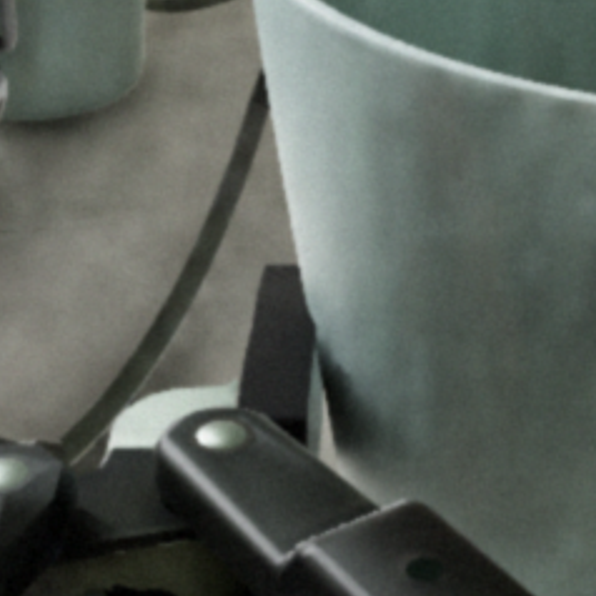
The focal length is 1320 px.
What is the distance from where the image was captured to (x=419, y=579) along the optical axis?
92mm

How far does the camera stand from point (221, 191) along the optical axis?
0.959 feet

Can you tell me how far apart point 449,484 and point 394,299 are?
0.072 feet

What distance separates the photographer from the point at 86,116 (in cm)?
37.6

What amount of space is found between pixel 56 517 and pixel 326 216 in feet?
0.12

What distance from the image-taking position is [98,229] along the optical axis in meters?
0.33

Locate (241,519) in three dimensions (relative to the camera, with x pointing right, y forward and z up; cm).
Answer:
(-0.4, 10.7, -1.7)

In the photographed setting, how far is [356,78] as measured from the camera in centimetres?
10.7

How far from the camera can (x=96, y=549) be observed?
11.4cm

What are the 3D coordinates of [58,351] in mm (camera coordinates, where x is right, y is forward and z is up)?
(-52, 294, -11)

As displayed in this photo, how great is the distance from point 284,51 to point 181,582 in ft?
0.15

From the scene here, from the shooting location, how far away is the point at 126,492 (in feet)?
0.40

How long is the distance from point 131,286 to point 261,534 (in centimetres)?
21.1

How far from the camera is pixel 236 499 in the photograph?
0.357ft

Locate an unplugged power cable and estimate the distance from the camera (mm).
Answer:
[149, 354], 272 mm
